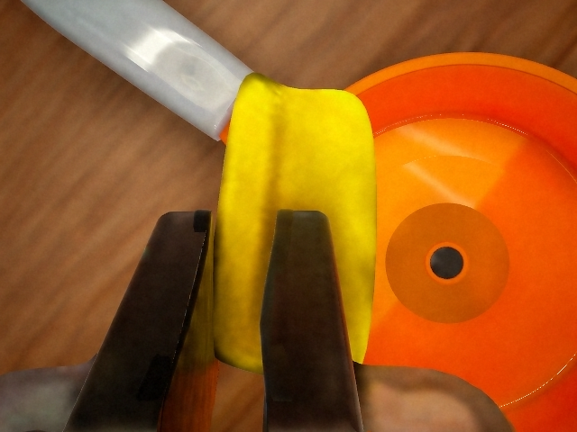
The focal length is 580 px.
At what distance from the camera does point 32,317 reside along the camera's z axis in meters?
0.16

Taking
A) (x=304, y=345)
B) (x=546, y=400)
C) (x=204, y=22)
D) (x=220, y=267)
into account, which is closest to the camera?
(x=304, y=345)

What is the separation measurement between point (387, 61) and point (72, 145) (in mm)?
87

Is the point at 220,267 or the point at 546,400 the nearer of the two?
the point at 220,267

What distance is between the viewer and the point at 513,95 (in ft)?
0.43

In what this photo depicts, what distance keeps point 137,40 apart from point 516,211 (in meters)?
0.10

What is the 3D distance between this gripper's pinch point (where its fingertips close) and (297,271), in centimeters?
2.0

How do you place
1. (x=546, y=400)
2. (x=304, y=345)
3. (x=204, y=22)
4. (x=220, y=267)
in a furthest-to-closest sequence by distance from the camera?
(x=204, y=22) > (x=546, y=400) > (x=220, y=267) > (x=304, y=345)

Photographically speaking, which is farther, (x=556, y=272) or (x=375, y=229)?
(x=556, y=272)

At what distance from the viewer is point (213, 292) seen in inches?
2.79

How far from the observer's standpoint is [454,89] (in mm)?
134

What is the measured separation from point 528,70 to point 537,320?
0.06 m

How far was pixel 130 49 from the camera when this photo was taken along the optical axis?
12.3cm

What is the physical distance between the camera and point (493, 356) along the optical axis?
0.461ft

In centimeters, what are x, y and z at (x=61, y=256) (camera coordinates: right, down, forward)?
(-6.2, 1.1, 15.6)

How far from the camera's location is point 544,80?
12.0 cm

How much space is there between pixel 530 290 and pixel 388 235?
37 millimetres

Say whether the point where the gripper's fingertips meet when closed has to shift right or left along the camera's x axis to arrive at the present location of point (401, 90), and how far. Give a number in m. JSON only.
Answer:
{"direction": "right", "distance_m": 0.031}

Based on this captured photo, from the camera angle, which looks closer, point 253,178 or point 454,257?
point 253,178

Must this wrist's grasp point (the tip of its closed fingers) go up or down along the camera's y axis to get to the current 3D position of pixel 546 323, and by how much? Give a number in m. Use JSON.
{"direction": "down", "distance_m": 0.018}

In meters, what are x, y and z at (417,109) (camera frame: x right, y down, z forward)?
(0.032, -0.027, 0.143)

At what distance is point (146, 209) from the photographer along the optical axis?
15.5cm

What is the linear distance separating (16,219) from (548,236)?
13.9 cm

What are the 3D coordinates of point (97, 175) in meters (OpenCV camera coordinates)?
(-0.052, -0.011, 0.156)

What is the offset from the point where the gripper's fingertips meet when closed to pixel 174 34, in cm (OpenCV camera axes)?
(-1.9, -4.7, 4.8)

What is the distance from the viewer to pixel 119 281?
0.510ft

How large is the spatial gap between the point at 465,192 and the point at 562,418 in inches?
2.19
